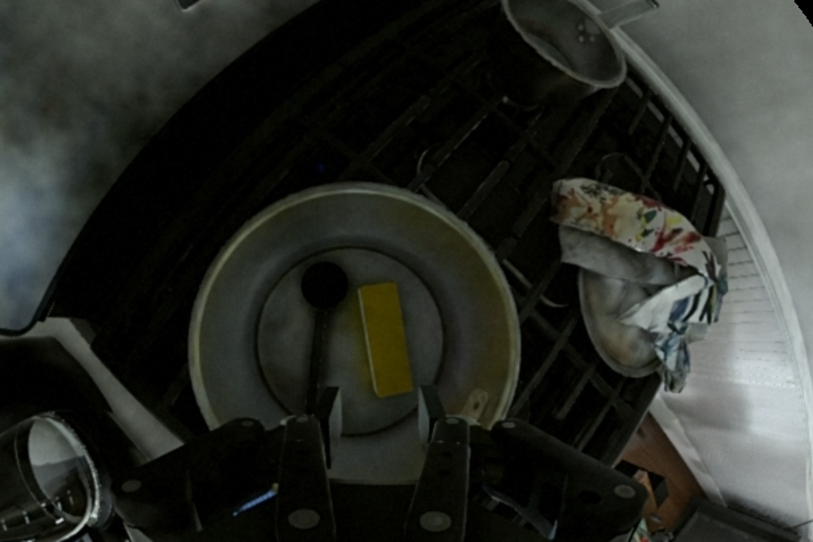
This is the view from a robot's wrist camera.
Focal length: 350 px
distance camera the patterned cloth at (643, 229)
I need it in mm. Format: JSON
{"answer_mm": 254}
Could you tell me the width of the yellow block in mm? Format: JSON
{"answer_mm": 28}
